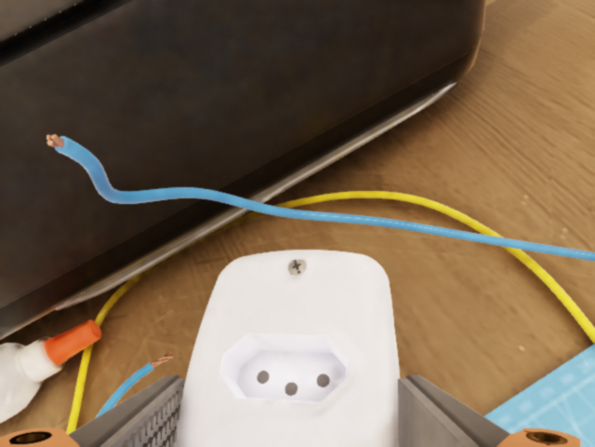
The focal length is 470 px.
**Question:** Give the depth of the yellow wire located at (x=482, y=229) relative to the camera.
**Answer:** 22.9 centimeters

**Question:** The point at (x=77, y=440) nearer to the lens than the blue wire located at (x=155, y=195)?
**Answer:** yep

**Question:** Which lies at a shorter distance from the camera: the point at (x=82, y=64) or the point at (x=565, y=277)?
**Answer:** the point at (x=82, y=64)

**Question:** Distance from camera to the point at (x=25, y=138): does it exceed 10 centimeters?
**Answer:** yep

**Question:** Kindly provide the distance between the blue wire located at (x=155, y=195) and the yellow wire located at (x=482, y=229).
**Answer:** 15.7 centimeters

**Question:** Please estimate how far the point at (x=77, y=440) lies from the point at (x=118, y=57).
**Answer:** 13.2 centimeters

